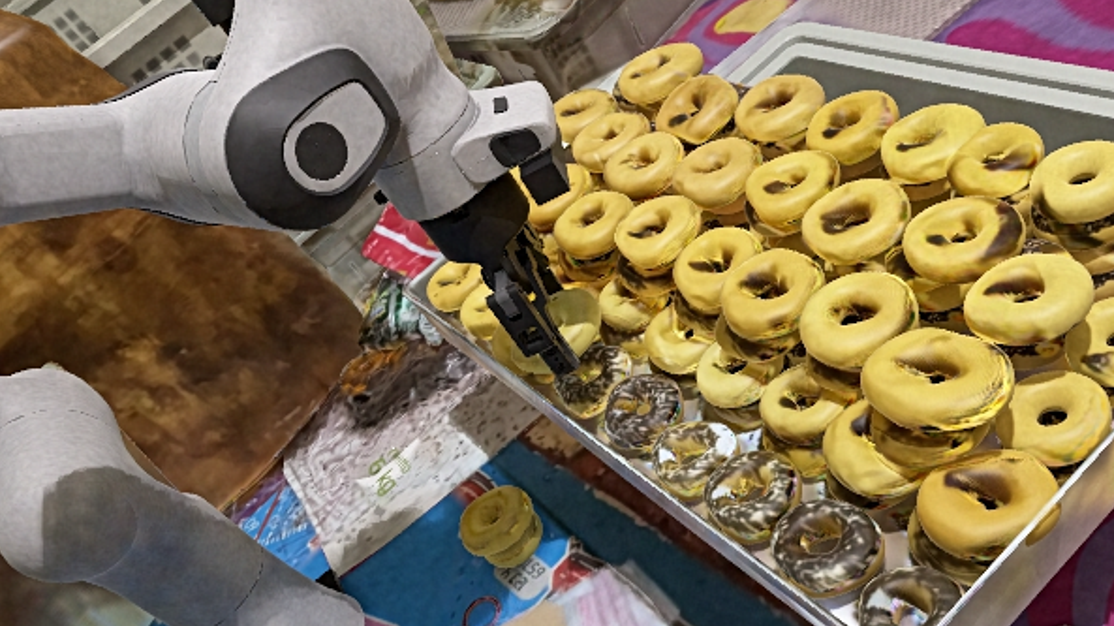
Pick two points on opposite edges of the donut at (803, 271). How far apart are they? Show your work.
Actual size ~ 7.8 cm
Opposite edges: (734, 330), (807, 257)
Size in the image = sqrt((807 - 734)**2 + (330 - 257)**2) = 103 px
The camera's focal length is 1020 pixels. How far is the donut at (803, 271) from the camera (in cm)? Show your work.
Depth = focal length * actual size / size in the image = 1020 * 7.8 / 103 = 77.2 cm
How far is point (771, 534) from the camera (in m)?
0.708
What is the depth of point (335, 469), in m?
1.278
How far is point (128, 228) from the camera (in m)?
1.186
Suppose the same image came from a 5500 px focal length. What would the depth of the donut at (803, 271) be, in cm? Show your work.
Depth = focal length * actual size / size in the image = 5500 * 7.8 / 103 = 416.5 cm
